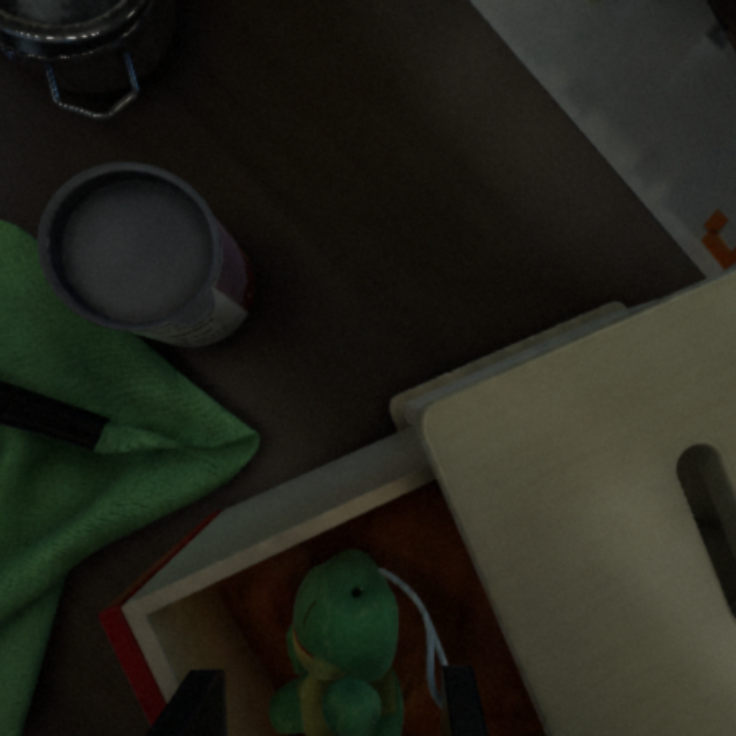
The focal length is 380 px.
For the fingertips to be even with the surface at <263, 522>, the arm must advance 4.0cm.
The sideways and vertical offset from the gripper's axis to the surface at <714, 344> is 11.2cm right and 8.9cm up.
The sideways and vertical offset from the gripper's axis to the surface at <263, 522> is 3.1cm left and 2.8cm up.
